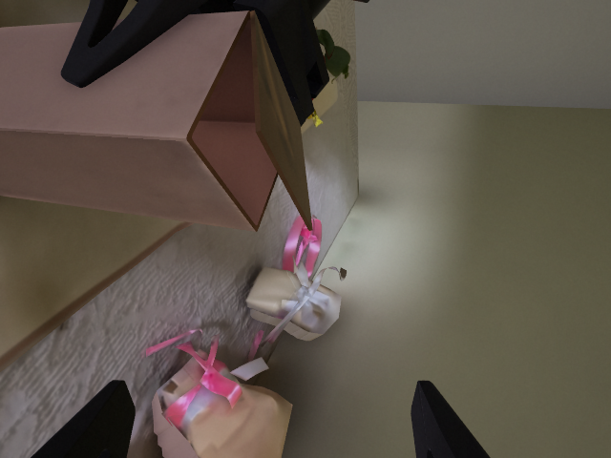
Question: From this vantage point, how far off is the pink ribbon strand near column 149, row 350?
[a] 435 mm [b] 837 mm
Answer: a

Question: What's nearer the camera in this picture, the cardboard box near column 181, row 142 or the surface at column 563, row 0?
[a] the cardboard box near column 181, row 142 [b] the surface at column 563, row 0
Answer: a

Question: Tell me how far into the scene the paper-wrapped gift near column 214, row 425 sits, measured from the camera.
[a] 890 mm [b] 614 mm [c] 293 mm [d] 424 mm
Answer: d

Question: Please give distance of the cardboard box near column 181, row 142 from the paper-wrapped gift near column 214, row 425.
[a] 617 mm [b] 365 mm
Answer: b

